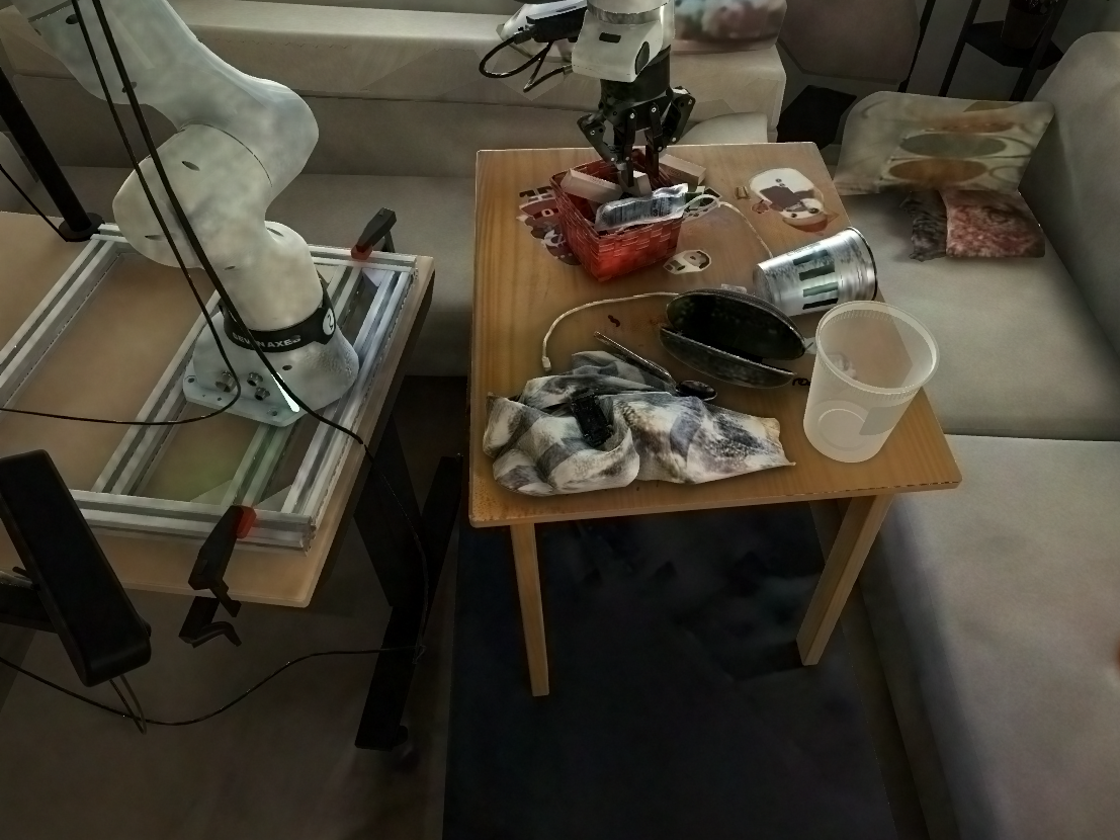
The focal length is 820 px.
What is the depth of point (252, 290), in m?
0.930
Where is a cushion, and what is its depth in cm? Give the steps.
Pixel: (974, 143)
Opposite edges: (841, 143), (1037, 143)
Apparent size = 1037 - 841 = 196 px
True size ≈ 44.8 cm
Distance = focal length × true size / apparent size = 820 × 44.8 / 196 = 187.4 cm
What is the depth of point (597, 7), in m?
0.776
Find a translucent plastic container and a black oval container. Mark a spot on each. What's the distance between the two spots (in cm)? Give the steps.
Translucent plastic container: at (862, 360), depth ≈ 86.2 cm
Black oval container: at (738, 348), depth ≈ 93.3 cm
Offset across the image ≈ 12.4 cm
Depth offset = 93.3 - 86.2 = 7.1 cm
Straight-line distance = √(offset across the image² + depth offset²) = √(12.4² + 7.1²) = 14.3 cm
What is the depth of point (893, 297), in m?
1.754
